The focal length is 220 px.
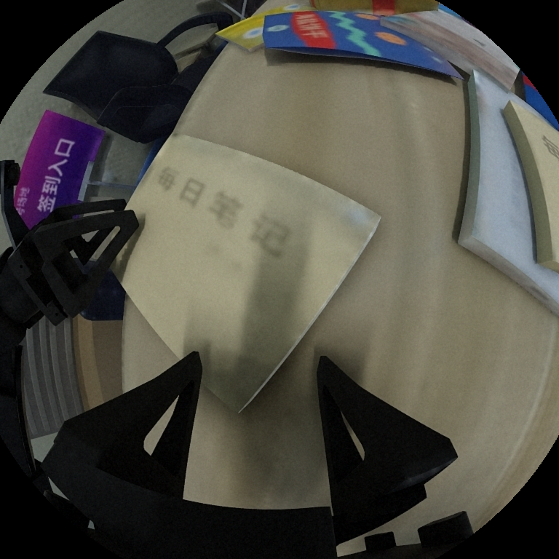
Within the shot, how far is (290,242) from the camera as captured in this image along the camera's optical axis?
0.369 feet

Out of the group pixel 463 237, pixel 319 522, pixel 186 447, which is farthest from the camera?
pixel 463 237

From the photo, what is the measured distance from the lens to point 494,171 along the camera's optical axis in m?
0.082

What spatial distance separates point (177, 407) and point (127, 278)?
0.396 ft

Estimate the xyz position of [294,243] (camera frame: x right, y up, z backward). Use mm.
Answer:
(8, 18, -112)

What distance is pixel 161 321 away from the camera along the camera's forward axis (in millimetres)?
135

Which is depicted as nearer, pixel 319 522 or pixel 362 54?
pixel 319 522

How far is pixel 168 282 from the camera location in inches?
5.37

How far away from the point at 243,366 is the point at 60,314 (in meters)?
0.141

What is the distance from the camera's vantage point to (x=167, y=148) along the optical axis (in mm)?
152

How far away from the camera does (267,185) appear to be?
119 millimetres

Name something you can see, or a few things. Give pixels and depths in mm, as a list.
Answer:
- cream notepad [227, 220]: 126 mm
- blue biscuit packet [303, 36]: 129 mm

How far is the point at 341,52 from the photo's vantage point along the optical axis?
12.4 cm

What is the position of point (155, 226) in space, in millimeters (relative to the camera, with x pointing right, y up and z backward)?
(-94, 40, -146)

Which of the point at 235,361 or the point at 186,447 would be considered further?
the point at 235,361

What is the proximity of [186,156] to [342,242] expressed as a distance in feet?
0.443

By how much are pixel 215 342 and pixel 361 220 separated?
104mm

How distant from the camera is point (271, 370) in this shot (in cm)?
10.9
